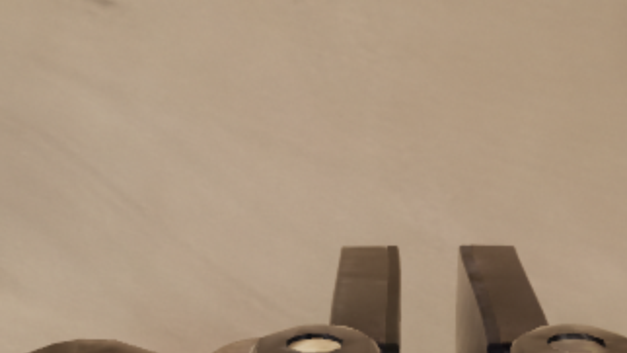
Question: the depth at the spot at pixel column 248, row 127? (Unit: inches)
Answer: Looks like 9.4 inches.

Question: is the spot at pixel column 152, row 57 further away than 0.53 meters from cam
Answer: No

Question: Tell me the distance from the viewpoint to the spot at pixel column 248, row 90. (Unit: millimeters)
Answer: 234 millimeters or so.

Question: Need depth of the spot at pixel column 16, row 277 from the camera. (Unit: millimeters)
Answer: That's 254 millimeters.

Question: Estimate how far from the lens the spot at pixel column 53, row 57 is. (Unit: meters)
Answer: 0.232 meters.

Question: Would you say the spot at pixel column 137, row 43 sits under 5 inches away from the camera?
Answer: No

